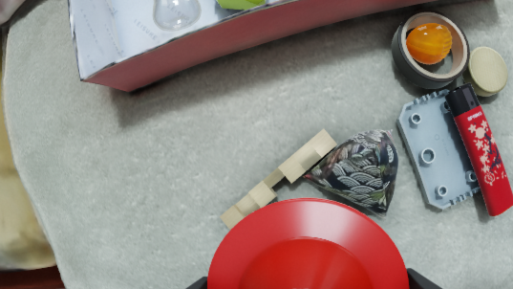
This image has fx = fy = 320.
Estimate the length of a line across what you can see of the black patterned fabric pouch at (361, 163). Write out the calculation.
True size ≈ 4.1 cm
Endpoints: (344, 197), (379, 130)
Size in pixels = √((379 - 344)² + (197 - 130)²) = 76 px
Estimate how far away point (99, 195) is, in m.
0.20
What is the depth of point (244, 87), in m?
0.19
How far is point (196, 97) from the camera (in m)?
0.19
